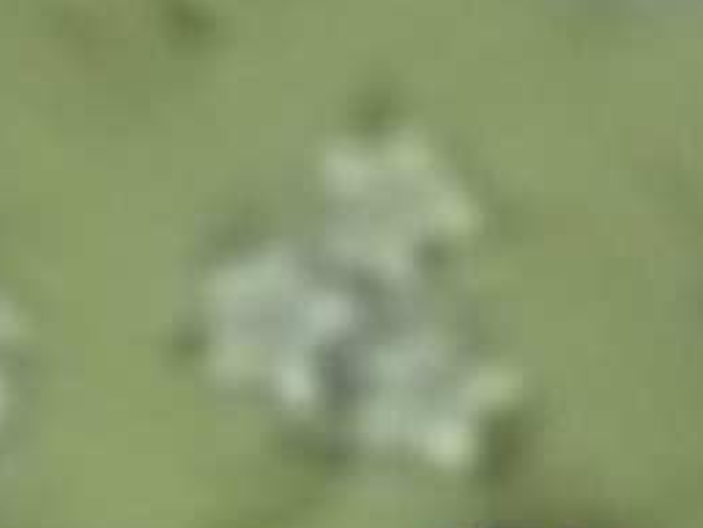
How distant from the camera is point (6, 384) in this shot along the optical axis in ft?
0.514

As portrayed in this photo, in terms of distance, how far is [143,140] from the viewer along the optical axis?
15.4 cm

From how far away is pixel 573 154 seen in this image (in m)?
0.153

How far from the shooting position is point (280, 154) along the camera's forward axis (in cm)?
15.4

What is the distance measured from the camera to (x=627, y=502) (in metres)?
0.156

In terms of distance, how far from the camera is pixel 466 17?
0.152 metres

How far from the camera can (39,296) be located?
0.156 meters

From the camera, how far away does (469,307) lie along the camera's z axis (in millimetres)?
155

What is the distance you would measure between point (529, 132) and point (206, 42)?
2.6 centimetres

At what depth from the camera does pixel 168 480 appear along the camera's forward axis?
0.157 m

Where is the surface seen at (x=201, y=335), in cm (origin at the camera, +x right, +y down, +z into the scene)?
(-1.2, 0.6, 15.6)

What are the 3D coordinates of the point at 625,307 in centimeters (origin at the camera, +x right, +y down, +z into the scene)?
(2.2, 0.3, 15.5)

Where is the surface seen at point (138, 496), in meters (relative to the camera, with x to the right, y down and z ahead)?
(-0.017, 0.019, 0.157)
